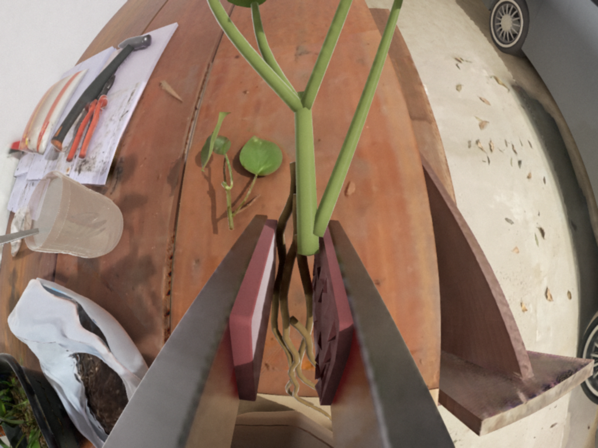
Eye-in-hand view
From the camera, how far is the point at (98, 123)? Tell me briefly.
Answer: Maybe 13.4 inches.
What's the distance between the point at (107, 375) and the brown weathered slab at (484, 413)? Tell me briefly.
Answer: Around 16.7 inches.
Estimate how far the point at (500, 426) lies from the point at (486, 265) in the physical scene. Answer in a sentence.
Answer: It comes to 10.6 inches.
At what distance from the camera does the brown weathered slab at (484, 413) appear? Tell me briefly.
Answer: Roughly 6.6 inches from the viewpoint.
